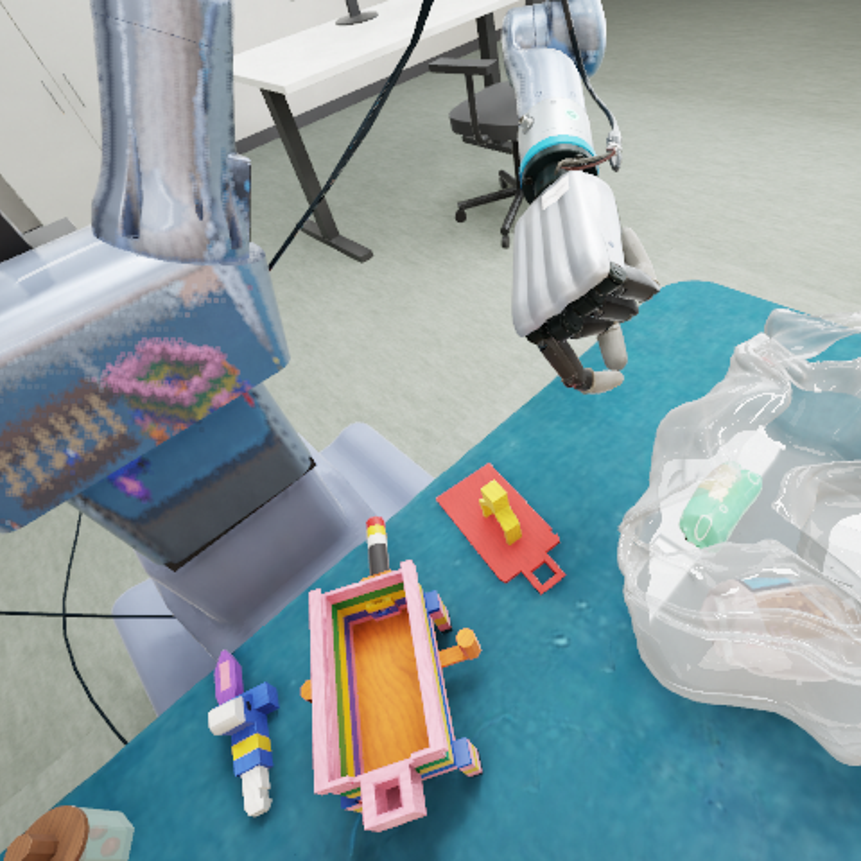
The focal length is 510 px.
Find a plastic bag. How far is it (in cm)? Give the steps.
Pixel: (860, 515)
Edge pixels: (766, 710), (847, 312)
Apparent span = √((847 − 766)² + (710 − 312)²) = 406 px
Physical span ≈ 30.6 cm
Depth = focal length × physical span ÷ apparent span = 510 × 30.6 ÷ 406 = 38.4 cm
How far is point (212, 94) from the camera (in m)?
0.352
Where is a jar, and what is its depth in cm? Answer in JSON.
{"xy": [113, 833], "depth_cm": 37.6}
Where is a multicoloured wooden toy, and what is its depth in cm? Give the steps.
Pixel: (359, 662)
Edge pixels: (301, 697), (446, 695)
Apparent span = √((446 − 301)² + (697 − 695)²) = 145 px
Physical span ≈ 11.0 cm
Depth = focal length × physical span ÷ apparent span = 510 × 11.0 ÷ 145 = 38.7 cm
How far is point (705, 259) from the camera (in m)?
2.020
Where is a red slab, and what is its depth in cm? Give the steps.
Pixel: (504, 512)
Edge pixels: (479, 554), (534, 510)
Apparent span = √((534 − 479)² + (554 − 510)²) = 70 px
Physical span ≈ 7.2 cm
Depth = focal length × physical span ÷ apparent span = 510 × 7.2 ÷ 70 = 52.5 cm
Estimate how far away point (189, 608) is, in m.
0.655
